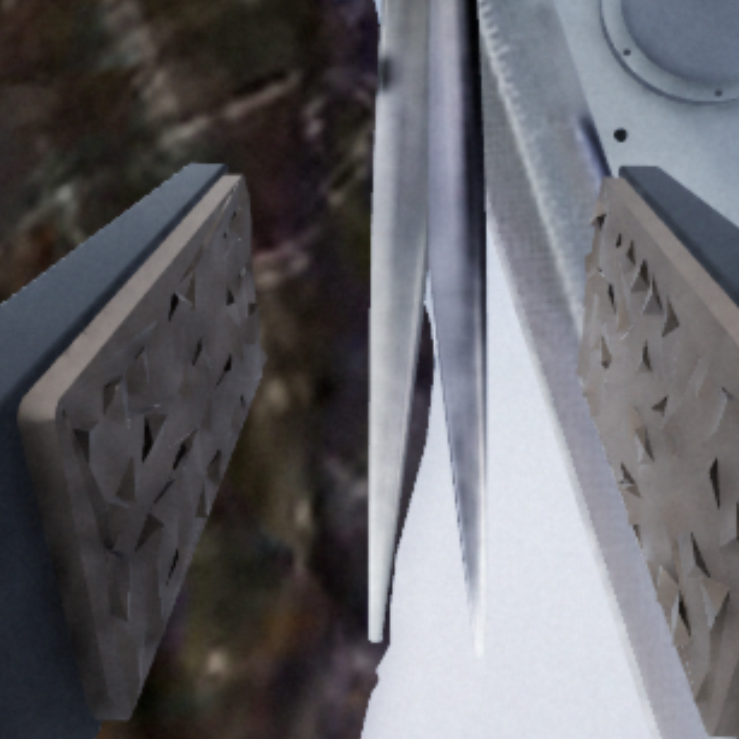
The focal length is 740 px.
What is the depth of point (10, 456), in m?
0.04
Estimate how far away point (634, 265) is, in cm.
6.4
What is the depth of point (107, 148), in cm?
19.4
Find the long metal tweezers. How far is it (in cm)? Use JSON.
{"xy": [451, 234], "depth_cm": 10.4}
